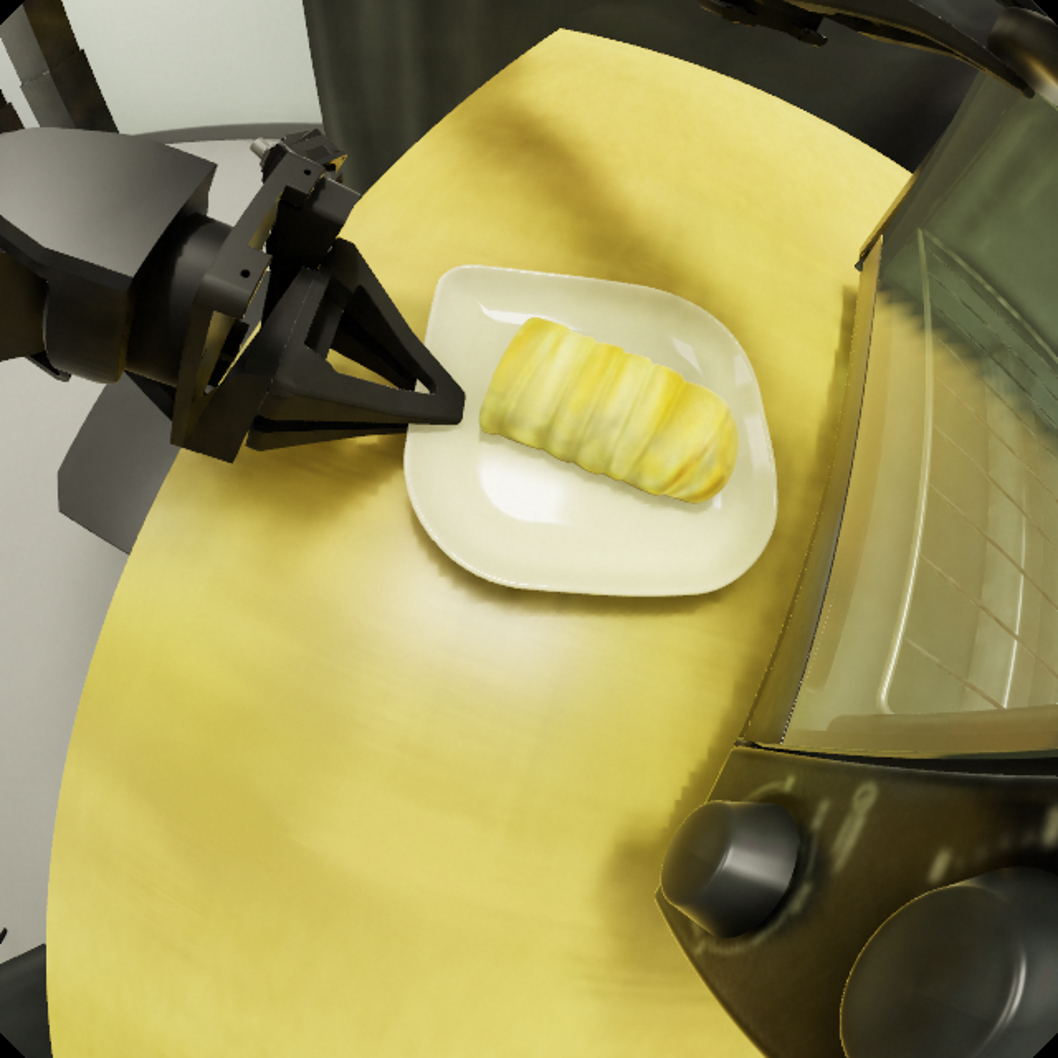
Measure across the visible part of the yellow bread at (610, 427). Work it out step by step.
Real size ≈ 4.9 cm
Edges: (593, 474), (638, 355)
Size in the image = √((638 - 593)² + (474 - 355)²) = 127 px
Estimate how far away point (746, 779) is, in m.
0.12
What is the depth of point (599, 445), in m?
0.17
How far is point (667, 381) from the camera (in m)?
0.17
